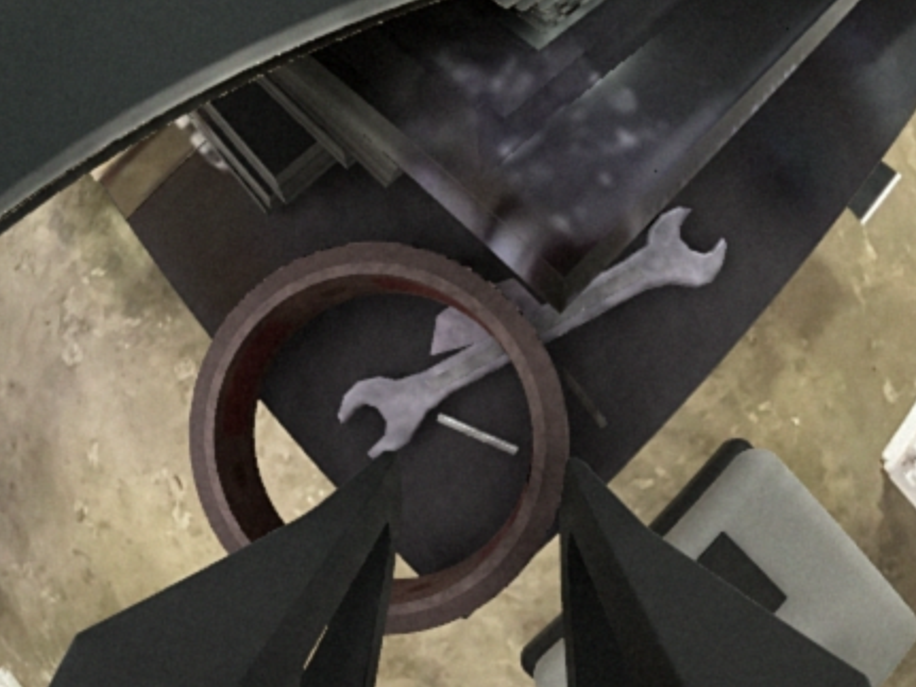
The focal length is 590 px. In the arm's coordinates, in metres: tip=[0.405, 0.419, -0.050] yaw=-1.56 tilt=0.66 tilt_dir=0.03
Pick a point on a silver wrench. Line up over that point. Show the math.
Silver wrench: at (623, 279)
Spot straight below the gripper: (485, 469)
Error right in the image ≈ 0.036 m
Error up in the image ≈ 0.054 m
Image right, in the arm's axes = (cos(yaw), sin(yaw)) = (cos(-1.56), sin(-1.56)) = (0.011, -1.000)
Image up, in the arm's axes = (-sin(yaw), cos(yaw)) = (1.000, 0.011)
Move = error right · image right + error up · image up = 0.036 · (0.011, -1.000) + 0.054 · (1.000, 0.011) = (0.054, -0.035) m
Target = tip + move = (0.405, 0.419) + (0.054, -0.035) = (0.459, 0.384) m
Length of the move = √(0.054² + (-0.035)²) = 0.064 m
Lined up before moving (within 0.02 m)? 0.064 ≥ 0.02, so no
